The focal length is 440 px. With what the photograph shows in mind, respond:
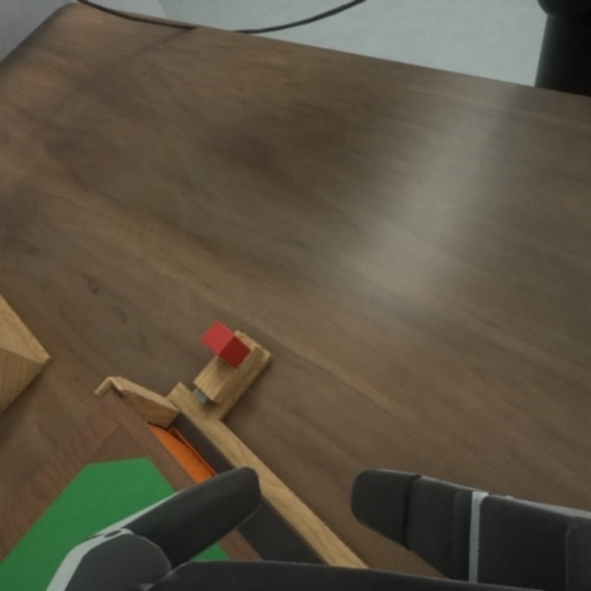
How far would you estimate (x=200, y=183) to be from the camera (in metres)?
0.400

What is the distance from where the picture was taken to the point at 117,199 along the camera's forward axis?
0.425m

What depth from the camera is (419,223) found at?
0.311 metres

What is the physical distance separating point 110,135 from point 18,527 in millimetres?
396

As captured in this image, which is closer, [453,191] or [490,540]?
[490,540]

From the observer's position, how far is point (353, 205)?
13.21 inches

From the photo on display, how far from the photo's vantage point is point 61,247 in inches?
16.48

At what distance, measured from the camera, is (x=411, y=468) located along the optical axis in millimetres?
242

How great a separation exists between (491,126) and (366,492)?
302 mm

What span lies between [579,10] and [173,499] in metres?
0.496

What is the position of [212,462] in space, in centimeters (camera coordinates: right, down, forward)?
(-5.0, 10.0, 26.3)

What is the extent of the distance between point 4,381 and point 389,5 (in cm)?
185.6

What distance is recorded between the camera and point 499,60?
1.365 metres

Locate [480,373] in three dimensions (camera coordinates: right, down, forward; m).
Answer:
(0.107, 0.045, 0.253)

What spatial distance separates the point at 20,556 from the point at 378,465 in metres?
0.186

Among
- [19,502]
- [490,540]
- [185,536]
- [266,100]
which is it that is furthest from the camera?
[266,100]

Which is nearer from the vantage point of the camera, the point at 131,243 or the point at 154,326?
the point at 154,326

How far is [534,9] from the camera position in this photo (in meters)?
1.419

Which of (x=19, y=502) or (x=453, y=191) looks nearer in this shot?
(x=19, y=502)

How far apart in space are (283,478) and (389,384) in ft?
0.277

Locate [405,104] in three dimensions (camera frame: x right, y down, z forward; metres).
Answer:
(0.092, -0.160, 0.367)

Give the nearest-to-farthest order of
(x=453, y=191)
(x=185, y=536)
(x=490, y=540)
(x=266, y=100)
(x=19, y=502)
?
(x=490, y=540) < (x=185, y=536) < (x=19, y=502) < (x=453, y=191) < (x=266, y=100)

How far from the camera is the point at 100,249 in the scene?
15.75 inches
